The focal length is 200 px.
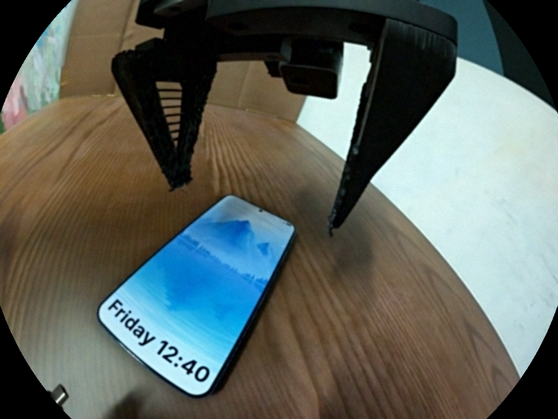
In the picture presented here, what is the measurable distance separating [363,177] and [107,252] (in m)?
0.16

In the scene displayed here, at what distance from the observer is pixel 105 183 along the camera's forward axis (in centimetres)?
14.7

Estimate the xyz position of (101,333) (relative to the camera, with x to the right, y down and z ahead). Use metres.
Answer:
(-0.096, 0.067, 0.064)

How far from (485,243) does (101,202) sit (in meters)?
0.51

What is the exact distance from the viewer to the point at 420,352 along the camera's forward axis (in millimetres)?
117

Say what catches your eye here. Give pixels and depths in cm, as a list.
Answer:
- blue phone (213, 254): 13.0 cm

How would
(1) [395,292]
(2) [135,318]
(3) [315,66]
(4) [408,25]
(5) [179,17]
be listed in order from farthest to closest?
(1) [395,292] → (3) [315,66] → (2) [135,318] → (5) [179,17] → (4) [408,25]

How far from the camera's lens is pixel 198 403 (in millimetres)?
61

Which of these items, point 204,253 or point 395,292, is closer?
point 204,253

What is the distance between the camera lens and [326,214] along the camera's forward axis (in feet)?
0.79

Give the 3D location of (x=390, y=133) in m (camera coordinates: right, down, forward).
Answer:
(0.030, -0.020, 0.046)

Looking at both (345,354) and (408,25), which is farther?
(345,354)

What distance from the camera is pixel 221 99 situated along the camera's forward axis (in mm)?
525

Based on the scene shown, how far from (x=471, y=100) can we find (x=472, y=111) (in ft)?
0.07

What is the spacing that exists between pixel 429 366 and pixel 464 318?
0.13m

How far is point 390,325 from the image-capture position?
13.6 cm

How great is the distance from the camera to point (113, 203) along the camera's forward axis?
0.444 feet

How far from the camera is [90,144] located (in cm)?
18.0
